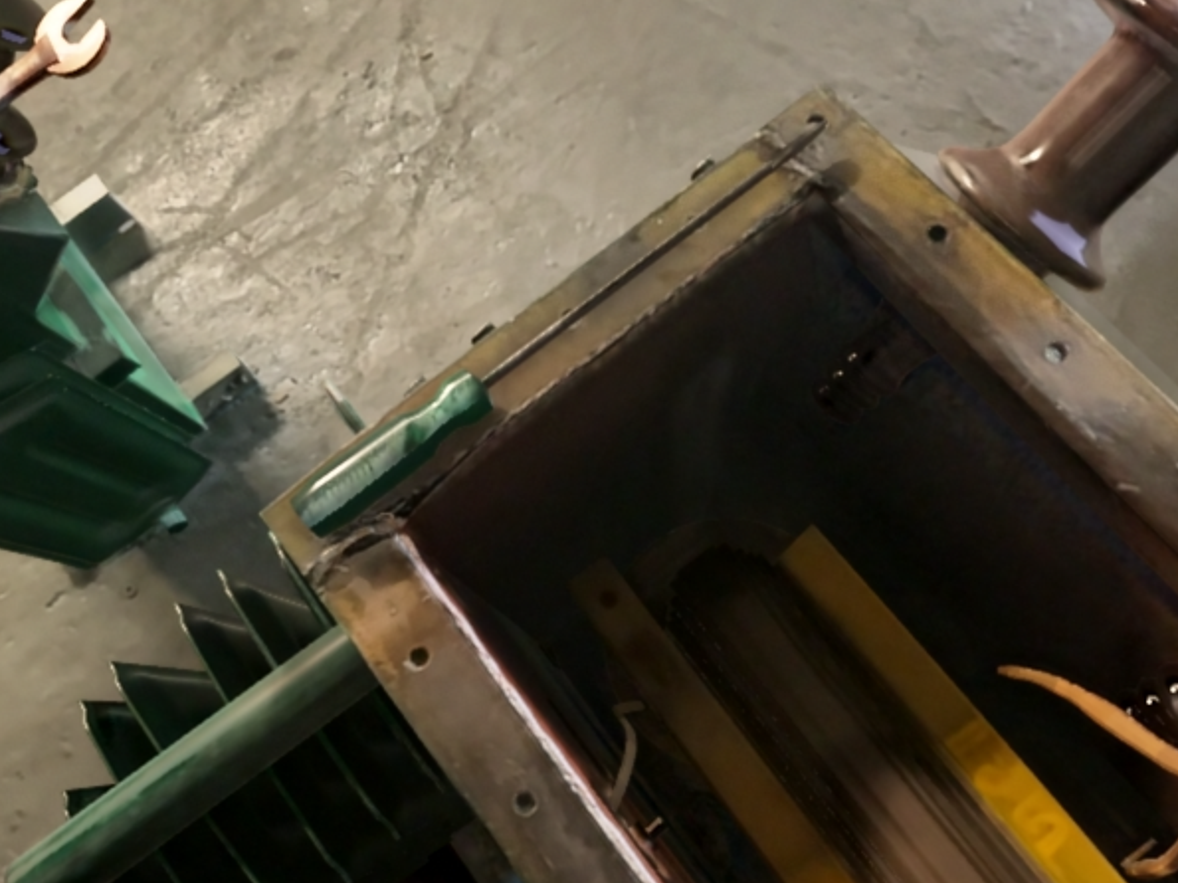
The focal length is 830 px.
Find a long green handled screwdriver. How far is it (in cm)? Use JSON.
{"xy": [345, 497], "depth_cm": 45.3}
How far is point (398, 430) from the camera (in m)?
0.46
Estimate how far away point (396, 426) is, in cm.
45.8
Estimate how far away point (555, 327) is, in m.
0.48
